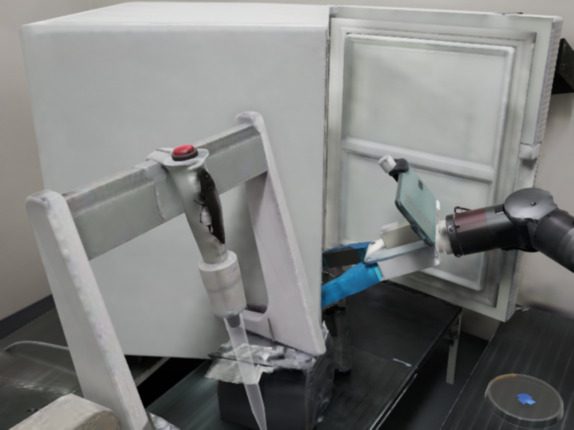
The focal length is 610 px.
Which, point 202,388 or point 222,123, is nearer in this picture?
point 222,123

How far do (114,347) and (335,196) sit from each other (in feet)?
2.059

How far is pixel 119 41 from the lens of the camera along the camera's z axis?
669 mm

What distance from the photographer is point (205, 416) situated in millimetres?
784

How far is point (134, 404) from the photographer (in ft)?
1.575

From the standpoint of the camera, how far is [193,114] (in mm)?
694

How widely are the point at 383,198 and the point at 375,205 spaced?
0.021 meters

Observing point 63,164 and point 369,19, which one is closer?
point 63,164

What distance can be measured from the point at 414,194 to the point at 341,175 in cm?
24.1

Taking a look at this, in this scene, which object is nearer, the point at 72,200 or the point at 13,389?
the point at 72,200

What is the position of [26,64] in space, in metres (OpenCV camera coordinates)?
(-0.295, -0.171, 0.694)

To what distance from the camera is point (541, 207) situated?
0.748 m

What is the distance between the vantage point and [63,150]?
0.725 meters

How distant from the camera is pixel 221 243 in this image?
0.551 meters

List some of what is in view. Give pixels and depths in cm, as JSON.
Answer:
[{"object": "clear petri dish", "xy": [501, 394], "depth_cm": 79.3}, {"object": "white pipette", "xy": [194, 192], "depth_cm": 52.1}]

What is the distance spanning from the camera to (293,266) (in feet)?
2.240

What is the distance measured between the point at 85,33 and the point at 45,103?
0.317ft

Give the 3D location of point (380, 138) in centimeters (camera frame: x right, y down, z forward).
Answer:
(14.6, -11.9, 95.0)
